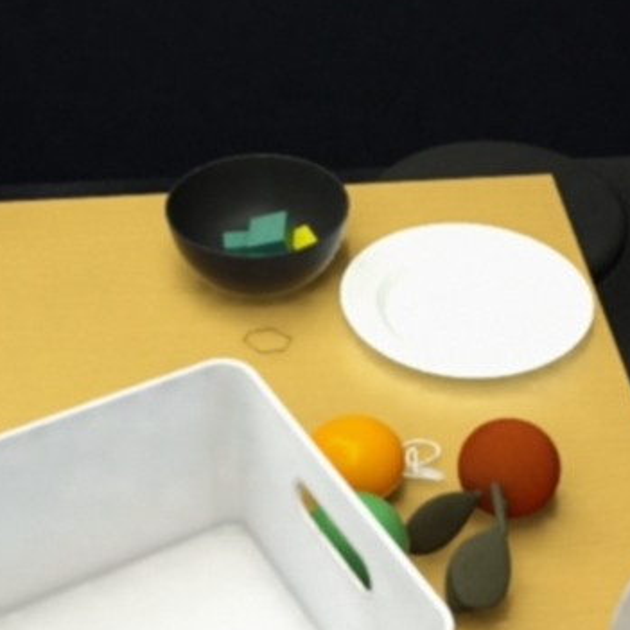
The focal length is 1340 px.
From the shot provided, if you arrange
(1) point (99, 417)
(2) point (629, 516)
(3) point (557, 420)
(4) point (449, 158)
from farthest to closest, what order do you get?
(4) point (449, 158) > (3) point (557, 420) > (2) point (629, 516) > (1) point (99, 417)

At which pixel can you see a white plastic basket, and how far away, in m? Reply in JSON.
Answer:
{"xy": [121, 598], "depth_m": 0.958}

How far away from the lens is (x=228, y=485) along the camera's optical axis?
987mm

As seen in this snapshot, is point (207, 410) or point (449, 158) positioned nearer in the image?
point (207, 410)

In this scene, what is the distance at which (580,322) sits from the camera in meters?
1.178

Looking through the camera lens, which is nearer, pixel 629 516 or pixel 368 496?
pixel 368 496

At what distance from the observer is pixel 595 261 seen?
1.934 metres

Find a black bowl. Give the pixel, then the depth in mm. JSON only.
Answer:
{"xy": [316, 198], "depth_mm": 1305}

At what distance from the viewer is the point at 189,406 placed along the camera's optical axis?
3.053ft

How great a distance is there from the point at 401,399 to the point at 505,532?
0.211 m

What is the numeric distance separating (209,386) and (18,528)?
163 millimetres

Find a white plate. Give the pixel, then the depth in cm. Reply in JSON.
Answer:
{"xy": [492, 297], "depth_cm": 123.7}

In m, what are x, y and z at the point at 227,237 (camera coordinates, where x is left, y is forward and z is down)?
(0.083, 1.278, -0.073)

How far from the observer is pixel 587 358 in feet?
3.837

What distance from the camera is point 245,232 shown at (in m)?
1.284

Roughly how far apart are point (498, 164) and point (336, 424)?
1.188 meters

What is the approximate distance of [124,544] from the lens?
96.9 centimetres

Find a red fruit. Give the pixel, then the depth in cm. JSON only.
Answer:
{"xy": [523, 456], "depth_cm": 97.8}

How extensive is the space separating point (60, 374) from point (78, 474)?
0.861 ft

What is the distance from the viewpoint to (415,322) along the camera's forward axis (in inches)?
47.62

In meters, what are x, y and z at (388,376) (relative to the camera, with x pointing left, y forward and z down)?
(-0.063, 1.154, 0.053)
